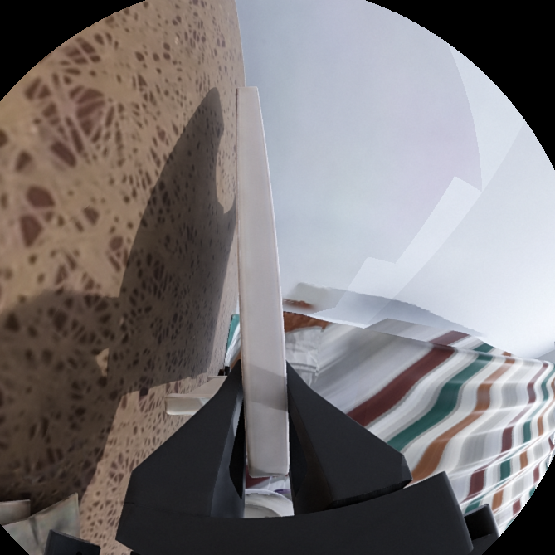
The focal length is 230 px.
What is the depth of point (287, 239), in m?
0.452
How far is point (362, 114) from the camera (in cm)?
19.5
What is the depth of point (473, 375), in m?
0.458
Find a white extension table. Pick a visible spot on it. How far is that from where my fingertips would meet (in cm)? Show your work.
Where the fingertips would meet: at (261, 367), depth ≈ 10.9 cm
White extension table: at (255, 183), depth ≈ 9.0 cm
Ahead = object depth - fingertip depth = 9.0 - 10.9 = -1.9 cm
Right of the fingertips ≈ -0.3 cm
Down from the fingertips ≈ -8.4 cm
Total distance = sqrt(ahead^2 + right^2 + down^2) = sqrt((-1.9)^2 + (-0.3)^2 + (-8.4)^2) = 8.6 cm
